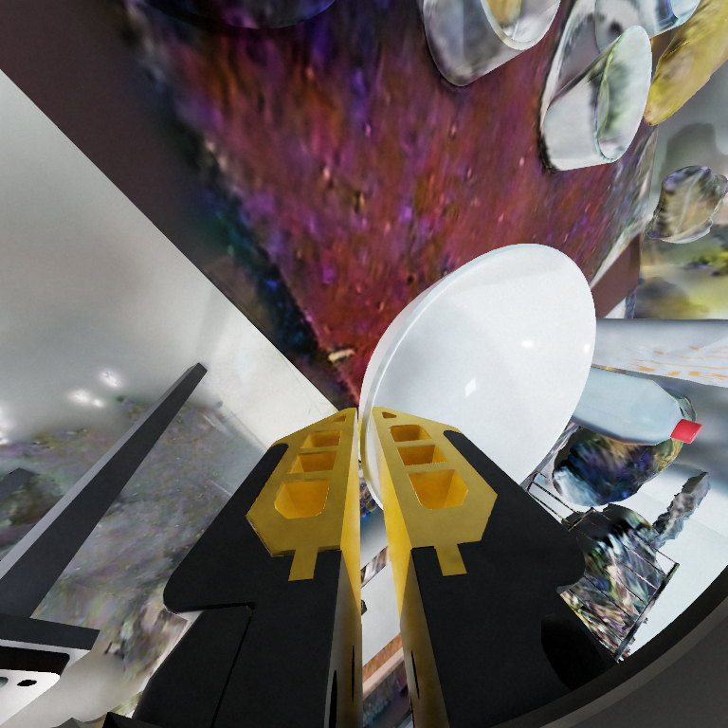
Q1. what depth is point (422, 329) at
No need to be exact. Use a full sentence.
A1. The image puts point (422, 329) at a depth of 13 cm.

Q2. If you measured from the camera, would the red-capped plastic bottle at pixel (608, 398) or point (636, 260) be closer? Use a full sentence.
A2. Between the red-capped plastic bottle at pixel (608, 398) and point (636, 260), the one that comes first in depth is the red-capped plastic bottle at pixel (608, 398).

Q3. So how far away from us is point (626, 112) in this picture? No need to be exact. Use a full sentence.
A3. In this image, the depth of point (626, 112) is roughly 23 cm.

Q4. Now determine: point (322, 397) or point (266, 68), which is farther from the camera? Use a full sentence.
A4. Given point (322, 397) and point (266, 68), the farther one from the lens is point (322, 397).

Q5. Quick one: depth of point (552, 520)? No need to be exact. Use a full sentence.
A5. The distance from the camera to point (552, 520) is 4 cm.

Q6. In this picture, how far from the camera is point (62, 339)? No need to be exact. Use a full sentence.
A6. The distance between the lens and point (62, 339) is 64 cm.

